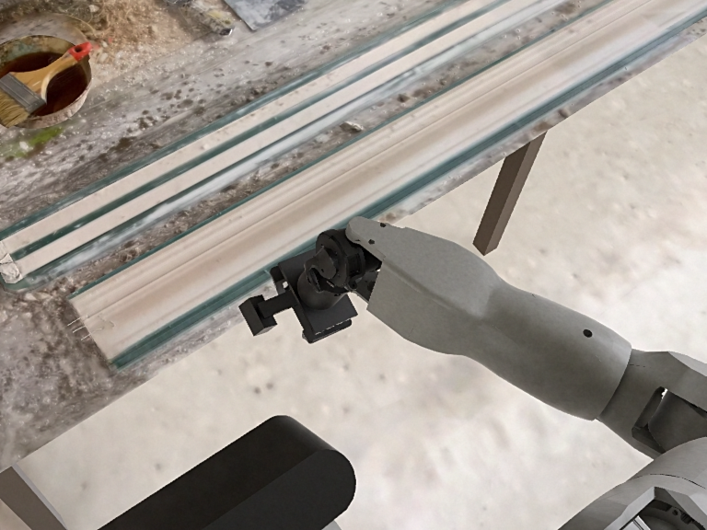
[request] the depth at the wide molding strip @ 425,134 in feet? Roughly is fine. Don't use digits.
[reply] Five feet.
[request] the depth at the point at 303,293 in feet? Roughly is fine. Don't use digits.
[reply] Three feet.
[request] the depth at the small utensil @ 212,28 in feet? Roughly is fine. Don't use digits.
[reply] Five feet.
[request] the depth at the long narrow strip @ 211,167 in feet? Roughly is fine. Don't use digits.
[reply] Five feet.
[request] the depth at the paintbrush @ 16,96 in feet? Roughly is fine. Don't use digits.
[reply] Five feet.
